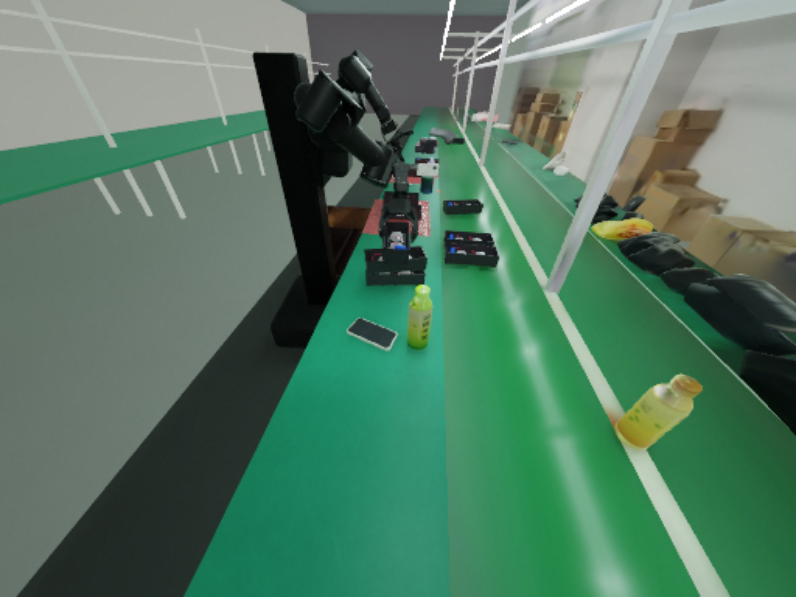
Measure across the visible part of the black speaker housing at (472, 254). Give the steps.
Real size ~ 22.3 cm
Endpoints: (444, 253), (498, 256)
Size in the image = sqrt((498 - 444)**2 + (256 - 253)**2) = 54 px
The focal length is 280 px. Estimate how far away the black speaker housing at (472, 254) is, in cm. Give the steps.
Distance from the camera = focal length * real size / size in the image = 280 * 22.3 / 54 = 115.6 cm
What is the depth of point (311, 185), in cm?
129.2
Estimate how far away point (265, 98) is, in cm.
109.3
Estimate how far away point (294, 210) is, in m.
1.37
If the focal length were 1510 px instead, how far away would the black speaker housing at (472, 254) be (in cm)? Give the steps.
Distance from the camera = focal length * real size / size in the image = 1510 * 22.3 / 54 = 623.6 cm
